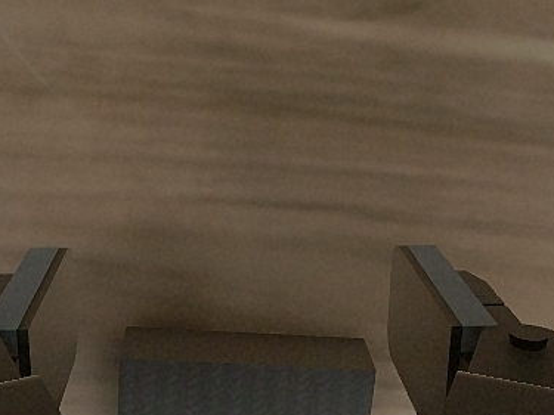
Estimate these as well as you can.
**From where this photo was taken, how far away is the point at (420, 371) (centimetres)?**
13.8 cm

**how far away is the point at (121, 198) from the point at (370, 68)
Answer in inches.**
2.9 in

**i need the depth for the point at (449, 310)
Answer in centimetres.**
12.6 cm

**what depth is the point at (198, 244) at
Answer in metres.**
0.234 m

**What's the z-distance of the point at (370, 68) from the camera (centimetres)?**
22.3 cm

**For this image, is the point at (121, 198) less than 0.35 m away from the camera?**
yes

